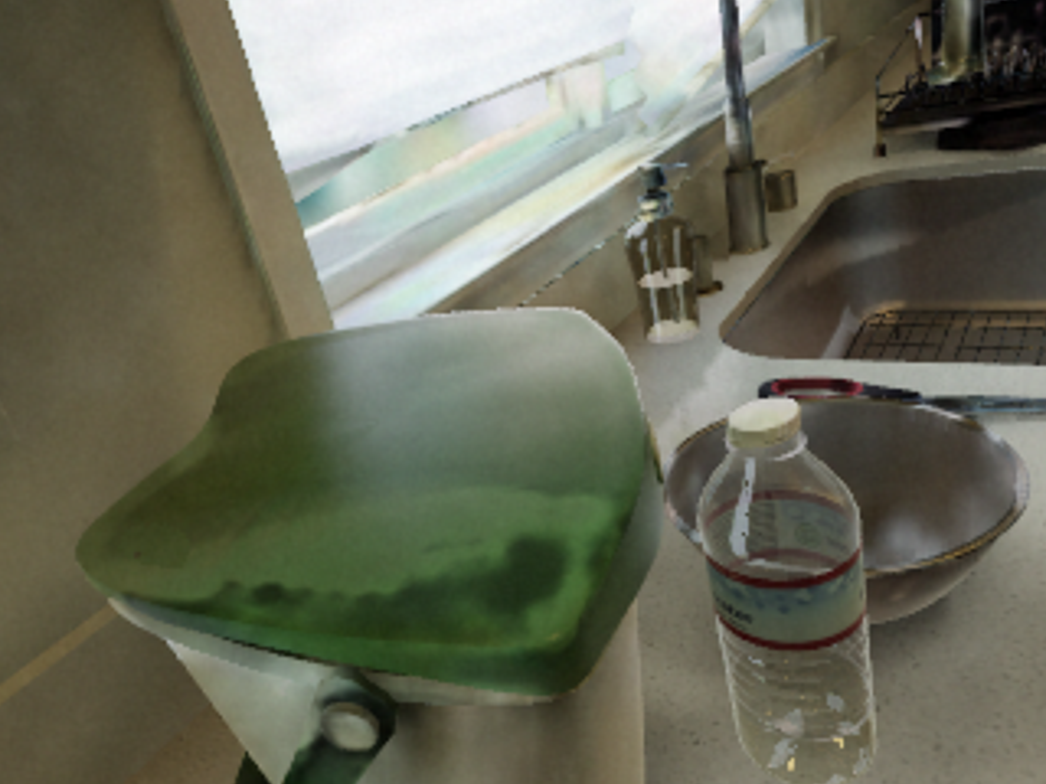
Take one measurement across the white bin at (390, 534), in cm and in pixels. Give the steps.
Real size ≈ 18.9 cm
Edges: (117, 611), (637, 644)
Size in pixels = √((637 − 117)² + (644 − 611)²) = 521 px
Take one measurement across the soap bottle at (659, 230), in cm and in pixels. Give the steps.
Real size ≈ 19.1 cm
Edges: (656, 163), (664, 342)
Size in pixels = √((664 − 656)² + (342 − 163)²) = 179 px
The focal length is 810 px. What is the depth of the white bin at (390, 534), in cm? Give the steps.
Depth = focal length × real size / size in pixels = 810 × 18.9 / 521 = 29.4 cm
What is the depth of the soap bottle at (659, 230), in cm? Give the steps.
Depth = focal length × real size / size in pixels = 810 × 19.1 / 179 = 86.4 cm
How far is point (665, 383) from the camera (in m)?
0.818
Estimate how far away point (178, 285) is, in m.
0.543
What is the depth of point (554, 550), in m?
0.252
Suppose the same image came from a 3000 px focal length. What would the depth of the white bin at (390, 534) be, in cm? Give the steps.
Depth = focal length × real size / size in pixels = 3000 × 18.9 / 521 = 108.8 cm
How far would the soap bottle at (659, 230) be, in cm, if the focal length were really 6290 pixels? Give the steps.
Depth = focal length × real size / size in pixels = 6290 × 19.1 / 179 = 671.2 cm
